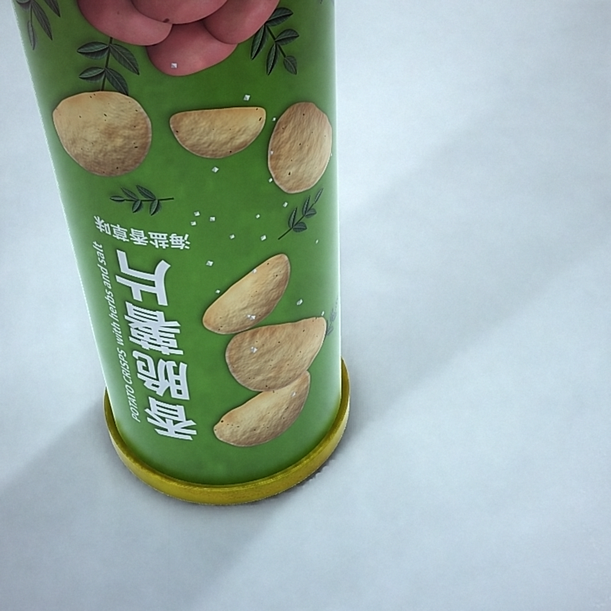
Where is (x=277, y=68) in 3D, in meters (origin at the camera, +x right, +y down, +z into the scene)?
(-0.005, -0.046, 0.221)

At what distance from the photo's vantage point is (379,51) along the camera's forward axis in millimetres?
461

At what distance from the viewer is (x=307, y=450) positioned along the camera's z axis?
312 millimetres

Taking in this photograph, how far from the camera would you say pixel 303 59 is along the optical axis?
225 mm

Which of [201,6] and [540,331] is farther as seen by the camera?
[540,331]

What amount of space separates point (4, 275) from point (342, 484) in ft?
0.46

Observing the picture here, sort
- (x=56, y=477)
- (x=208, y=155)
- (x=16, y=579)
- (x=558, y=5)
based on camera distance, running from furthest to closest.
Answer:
1. (x=558, y=5)
2. (x=56, y=477)
3. (x=16, y=579)
4. (x=208, y=155)

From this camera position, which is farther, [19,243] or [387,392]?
[19,243]

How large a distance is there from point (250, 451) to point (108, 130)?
107 mm

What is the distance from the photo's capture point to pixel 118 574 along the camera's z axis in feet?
0.98

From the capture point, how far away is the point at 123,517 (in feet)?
1.01

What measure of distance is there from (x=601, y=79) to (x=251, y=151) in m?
0.25

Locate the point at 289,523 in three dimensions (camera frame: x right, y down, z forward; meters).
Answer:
(-0.004, 0.059, 0.307)

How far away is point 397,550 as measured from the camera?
30.0 centimetres

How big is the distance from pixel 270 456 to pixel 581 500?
86mm

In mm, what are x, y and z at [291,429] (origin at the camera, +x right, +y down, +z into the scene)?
(-4, 33, 300)

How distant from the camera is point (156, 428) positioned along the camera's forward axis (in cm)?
29.6

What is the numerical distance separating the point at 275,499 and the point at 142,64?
142mm

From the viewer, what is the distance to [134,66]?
0.694ft

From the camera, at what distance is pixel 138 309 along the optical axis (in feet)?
0.86

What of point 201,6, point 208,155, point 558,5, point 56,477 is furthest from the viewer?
point 558,5

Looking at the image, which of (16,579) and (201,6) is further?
(16,579)

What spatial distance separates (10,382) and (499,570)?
0.508 feet
